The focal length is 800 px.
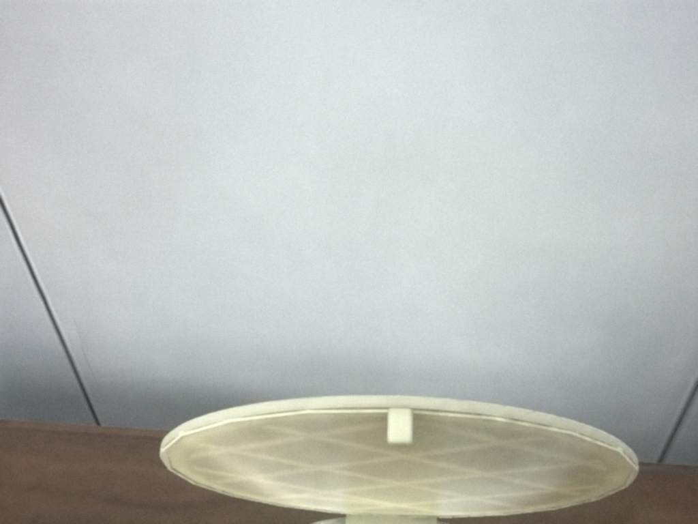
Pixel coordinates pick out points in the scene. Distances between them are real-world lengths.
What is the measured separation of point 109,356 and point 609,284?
0.323 meters

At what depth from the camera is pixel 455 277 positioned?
0.433 m

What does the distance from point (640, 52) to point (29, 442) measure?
13.80 inches

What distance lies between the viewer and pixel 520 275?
426mm

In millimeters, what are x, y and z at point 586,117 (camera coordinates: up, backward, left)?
(63, -351, -104)

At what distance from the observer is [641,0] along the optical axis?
0.310 m

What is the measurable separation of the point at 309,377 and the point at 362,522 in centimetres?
30.5

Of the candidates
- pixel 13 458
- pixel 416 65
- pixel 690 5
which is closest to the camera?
pixel 690 5

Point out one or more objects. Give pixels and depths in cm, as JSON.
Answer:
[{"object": "cream colored bin", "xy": [308, 462], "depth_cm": 16.6}]

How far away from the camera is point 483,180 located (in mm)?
383

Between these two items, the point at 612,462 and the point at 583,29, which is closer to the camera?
the point at 612,462

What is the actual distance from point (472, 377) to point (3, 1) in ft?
1.069

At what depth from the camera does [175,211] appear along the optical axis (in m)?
0.431

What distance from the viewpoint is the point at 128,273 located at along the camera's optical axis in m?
0.474

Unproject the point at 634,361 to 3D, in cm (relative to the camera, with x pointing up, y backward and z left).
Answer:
(-5.7, -45.9, -16.3)

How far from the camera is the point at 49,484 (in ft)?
1.326

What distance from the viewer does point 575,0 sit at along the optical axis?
1.030ft

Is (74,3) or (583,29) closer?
(583,29)
